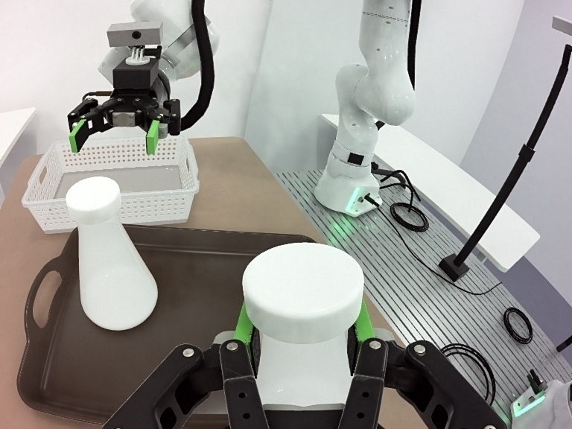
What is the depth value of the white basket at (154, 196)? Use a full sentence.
The white basket at (154, 196) lies at roughly 0.407 meters from the camera.
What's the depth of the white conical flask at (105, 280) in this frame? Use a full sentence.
The photo places the white conical flask at (105, 280) at a depth of 0.261 meters.
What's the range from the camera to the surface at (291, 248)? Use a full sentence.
The distance from the camera to the surface at (291, 248) is 0.148 meters.
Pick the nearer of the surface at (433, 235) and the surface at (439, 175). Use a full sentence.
Between the surface at (433, 235) and the surface at (439, 175), the lens is nearest to the surface at (433, 235).
